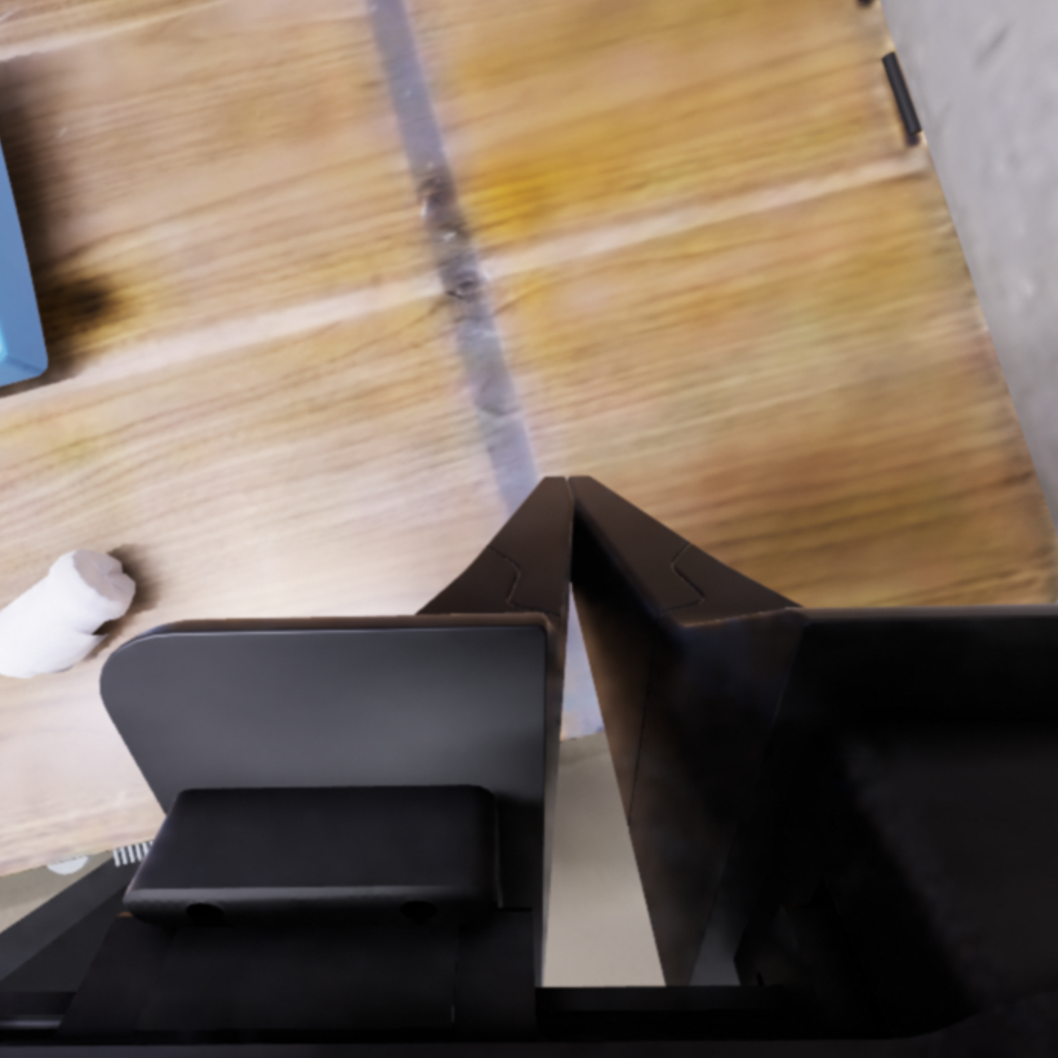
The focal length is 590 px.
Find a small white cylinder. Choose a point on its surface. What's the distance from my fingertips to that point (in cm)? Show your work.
Where the fingertips would meet: at (565, 502), depth: about 11.0 cm
Small white cylinder: at (11, 642), depth: about 24.4 cm
Ahead = object depth - fingertip depth = 24.4 - 11.0 = 13.4 cm
Right of the fingertips: about -21.8 cm
Down from the fingertips: about 5.2 cm
Straight-line distance = sqrt(ahead^2 + right^2 + down^2) = sqrt(13.4^2 + (-21.8)^2 + 5.2^2) = 26.1 cm
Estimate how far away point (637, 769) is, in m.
0.072
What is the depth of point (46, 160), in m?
0.291
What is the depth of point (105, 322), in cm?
28.4
